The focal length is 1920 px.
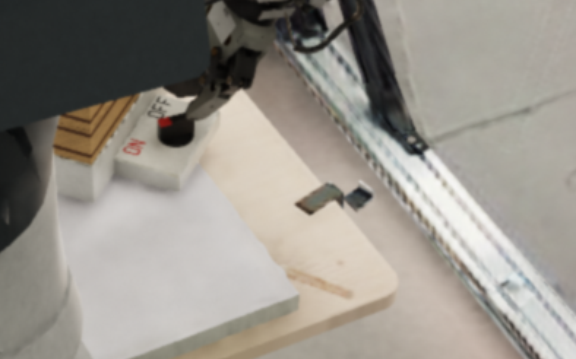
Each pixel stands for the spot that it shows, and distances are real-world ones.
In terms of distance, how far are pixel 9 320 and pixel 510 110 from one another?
70.49 inches

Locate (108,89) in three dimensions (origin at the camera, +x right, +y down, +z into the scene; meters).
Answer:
(-0.094, -0.047, 1.010)

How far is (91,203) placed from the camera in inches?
68.85

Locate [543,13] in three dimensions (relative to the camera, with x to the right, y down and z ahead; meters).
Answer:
(0.410, -0.266, 3.076)

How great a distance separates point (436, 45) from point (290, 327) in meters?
1.39

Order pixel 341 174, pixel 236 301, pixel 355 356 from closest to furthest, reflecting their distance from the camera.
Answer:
pixel 236 301 < pixel 355 356 < pixel 341 174

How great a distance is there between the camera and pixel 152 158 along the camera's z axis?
1.76 m

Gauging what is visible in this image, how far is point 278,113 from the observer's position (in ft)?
9.39

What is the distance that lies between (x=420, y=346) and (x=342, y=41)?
25.75 inches

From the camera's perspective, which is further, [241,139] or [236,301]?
[241,139]

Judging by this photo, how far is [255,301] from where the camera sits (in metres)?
1.67

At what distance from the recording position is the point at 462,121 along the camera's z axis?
286.6 cm

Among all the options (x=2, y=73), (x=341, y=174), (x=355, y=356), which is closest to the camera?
(x=2, y=73)

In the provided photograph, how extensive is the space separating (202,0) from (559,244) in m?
1.72

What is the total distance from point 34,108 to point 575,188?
1.85 m

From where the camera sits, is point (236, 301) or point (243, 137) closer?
point (236, 301)

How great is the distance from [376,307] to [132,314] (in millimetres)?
221

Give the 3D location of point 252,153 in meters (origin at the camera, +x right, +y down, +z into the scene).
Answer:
(-0.034, -0.025, 1.841)

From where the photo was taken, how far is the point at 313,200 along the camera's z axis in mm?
1791

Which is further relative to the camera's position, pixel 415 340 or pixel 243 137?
pixel 415 340

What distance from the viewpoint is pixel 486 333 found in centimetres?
254.2

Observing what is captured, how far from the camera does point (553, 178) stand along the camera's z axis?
2.78 meters

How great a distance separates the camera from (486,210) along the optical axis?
2.72 meters
